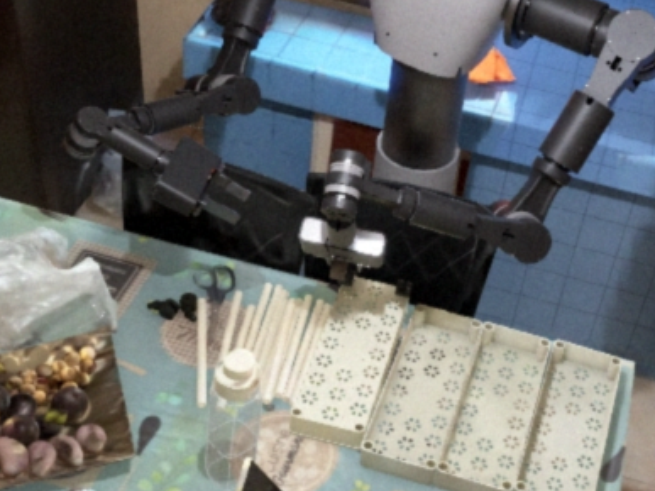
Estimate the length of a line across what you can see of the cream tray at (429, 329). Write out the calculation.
Physical size ≈ 13.5 cm
Edges: (385, 382), (456, 404)
Apparent size = √((456 - 385)² + (404 - 382)²) = 74 px
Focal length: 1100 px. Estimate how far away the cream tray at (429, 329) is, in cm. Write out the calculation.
Distance from the camera = focal length · physical size / apparent size = 1100 · 13.5 / 74 = 200.7 cm
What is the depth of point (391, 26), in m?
2.09
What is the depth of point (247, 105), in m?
2.15
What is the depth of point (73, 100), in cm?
305.5
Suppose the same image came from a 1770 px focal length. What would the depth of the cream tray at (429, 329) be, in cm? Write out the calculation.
Distance from the camera = focal length · physical size / apparent size = 1770 · 13.5 / 74 = 322.9 cm
